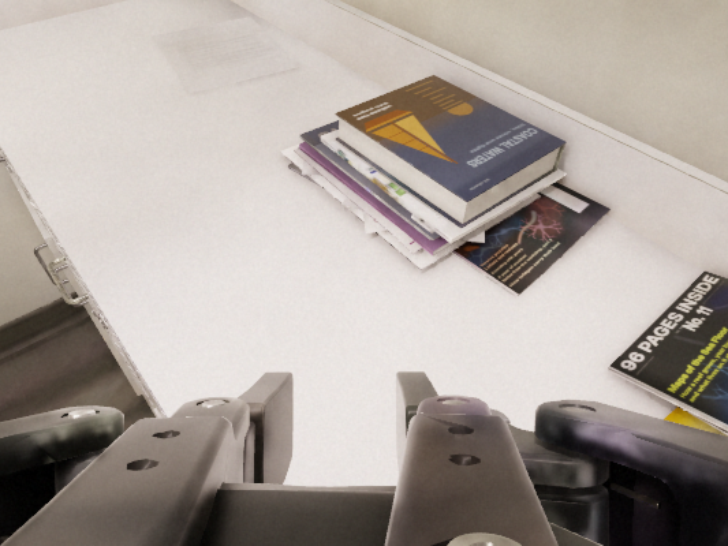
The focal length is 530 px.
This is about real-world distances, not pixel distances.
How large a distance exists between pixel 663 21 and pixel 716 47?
0.06 metres

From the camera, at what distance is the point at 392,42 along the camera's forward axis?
0.88 m

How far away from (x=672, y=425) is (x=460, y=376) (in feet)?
1.53

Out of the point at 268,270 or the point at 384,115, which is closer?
the point at 268,270

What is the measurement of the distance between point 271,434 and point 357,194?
1.995ft

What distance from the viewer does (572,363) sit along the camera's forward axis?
53.8cm

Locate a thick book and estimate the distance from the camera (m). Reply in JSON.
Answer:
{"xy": [432, 150], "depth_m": 0.659}

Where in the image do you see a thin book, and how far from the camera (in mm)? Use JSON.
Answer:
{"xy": [396, 193], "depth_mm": 664}

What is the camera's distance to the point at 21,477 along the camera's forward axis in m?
0.08

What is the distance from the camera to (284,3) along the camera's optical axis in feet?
3.52

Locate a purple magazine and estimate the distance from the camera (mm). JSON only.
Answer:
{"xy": [400, 223], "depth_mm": 648}

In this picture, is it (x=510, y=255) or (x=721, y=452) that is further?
(x=510, y=255)

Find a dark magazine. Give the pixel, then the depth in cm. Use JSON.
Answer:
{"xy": [537, 223], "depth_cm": 67.7}

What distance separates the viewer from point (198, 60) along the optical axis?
1.02 metres

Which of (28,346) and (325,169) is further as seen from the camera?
(28,346)

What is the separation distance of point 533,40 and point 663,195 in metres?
0.26

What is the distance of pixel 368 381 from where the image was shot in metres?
0.53

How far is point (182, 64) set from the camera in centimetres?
100.9

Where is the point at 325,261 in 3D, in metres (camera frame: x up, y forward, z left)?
(0.014, 0.643, 0.046)

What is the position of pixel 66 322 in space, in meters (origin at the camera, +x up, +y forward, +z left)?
(-0.155, 1.663, 0.926)

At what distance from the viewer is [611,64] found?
2.040ft
